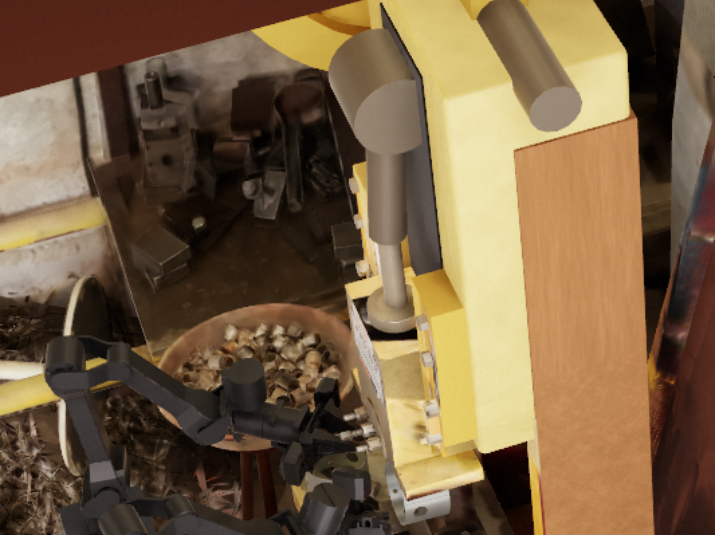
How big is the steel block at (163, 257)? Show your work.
True span ≈ 11.0 cm
Endpoints: (145, 233), (178, 277)
Span in the image = √((178 − 145)² + (277 − 233)²) = 55 px
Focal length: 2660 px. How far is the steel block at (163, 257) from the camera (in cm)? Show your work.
Depth = focal length × true span ÷ span in the image = 2660 × 11.0 ÷ 55 = 532.0 cm
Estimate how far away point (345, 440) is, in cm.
401.2
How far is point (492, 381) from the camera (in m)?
3.75
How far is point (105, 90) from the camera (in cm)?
521.2
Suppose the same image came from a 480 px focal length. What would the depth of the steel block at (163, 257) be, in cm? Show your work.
Depth = focal length × true span ÷ span in the image = 480 × 11.0 ÷ 55 = 96.0 cm
